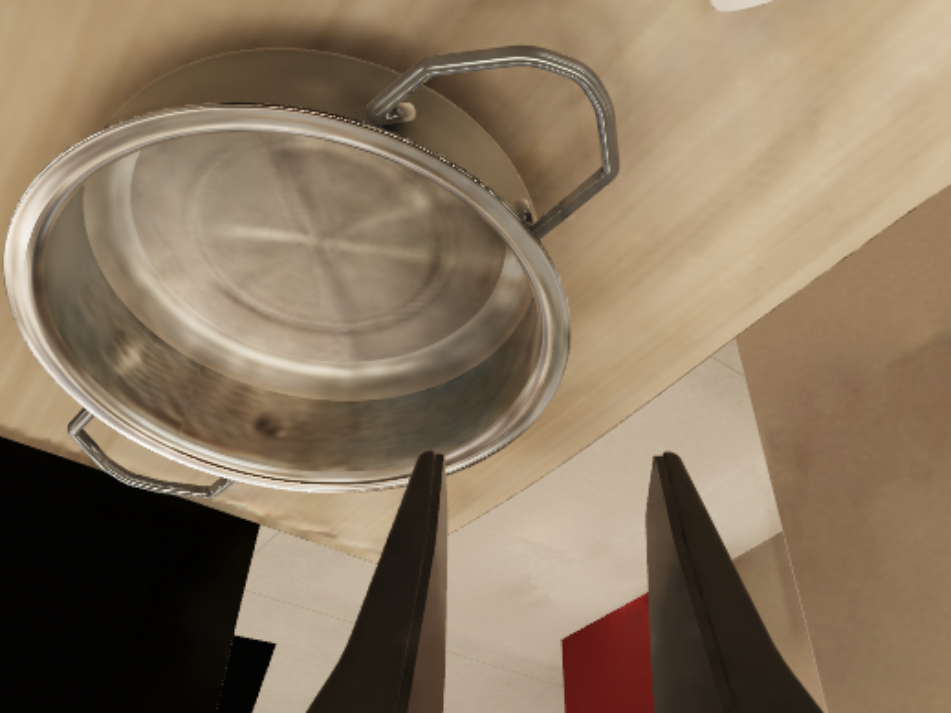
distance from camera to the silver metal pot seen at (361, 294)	0.185m
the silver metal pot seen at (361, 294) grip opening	0.094m
